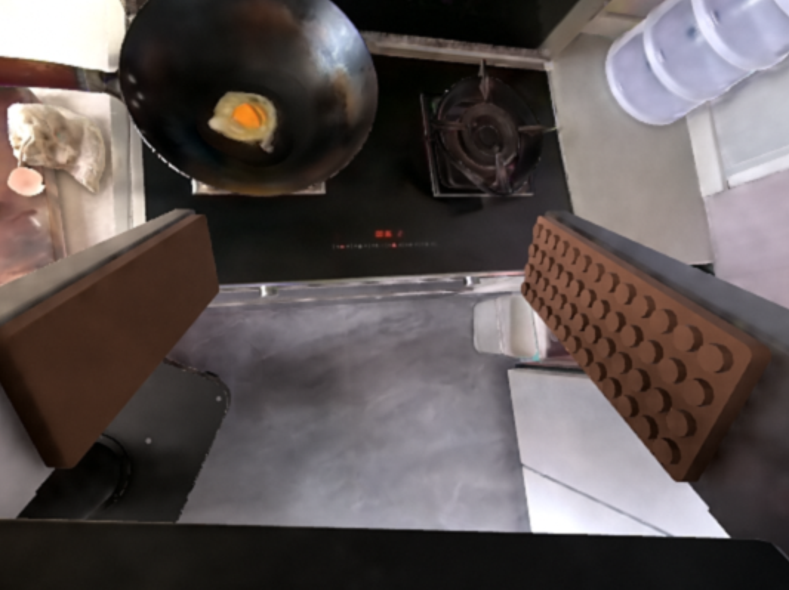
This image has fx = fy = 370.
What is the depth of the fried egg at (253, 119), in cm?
57.2
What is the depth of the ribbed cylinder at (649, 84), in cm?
90.7
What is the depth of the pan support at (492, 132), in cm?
75.3
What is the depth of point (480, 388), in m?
1.57
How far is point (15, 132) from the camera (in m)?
0.56
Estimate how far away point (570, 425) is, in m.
1.26
